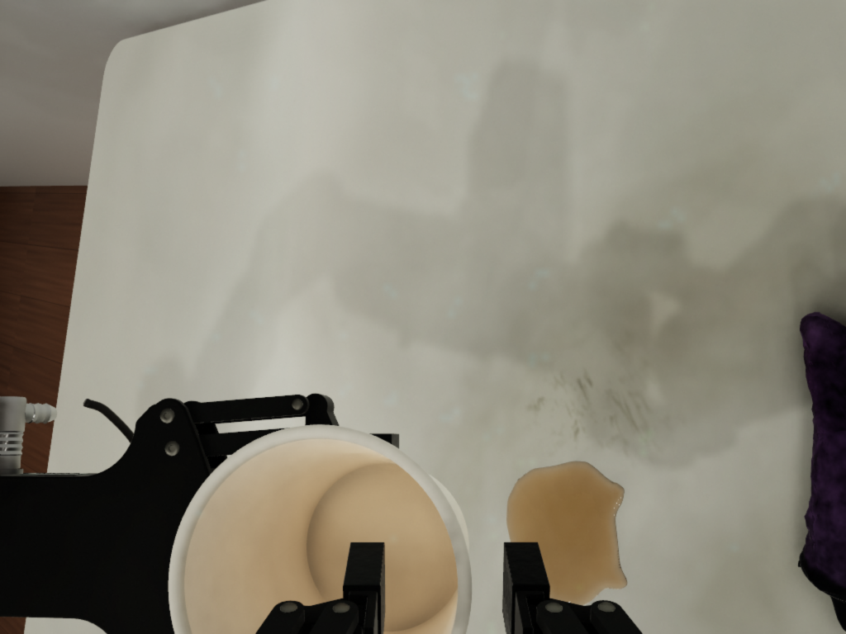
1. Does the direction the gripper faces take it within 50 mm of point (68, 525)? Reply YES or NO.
NO
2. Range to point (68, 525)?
about 266 mm
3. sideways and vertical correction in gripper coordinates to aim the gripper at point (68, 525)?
left: 114 mm, then down: 17 mm
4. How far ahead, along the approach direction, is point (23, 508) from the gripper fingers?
about 66 mm
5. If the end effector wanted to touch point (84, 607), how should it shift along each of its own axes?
left: 108 mm, then down: 40 mm, then forward: 54 mm
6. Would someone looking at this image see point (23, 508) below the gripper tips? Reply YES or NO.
NO
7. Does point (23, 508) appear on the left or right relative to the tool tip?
left
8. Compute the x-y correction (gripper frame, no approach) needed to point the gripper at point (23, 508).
left: 129 mm, then down: 13 mm
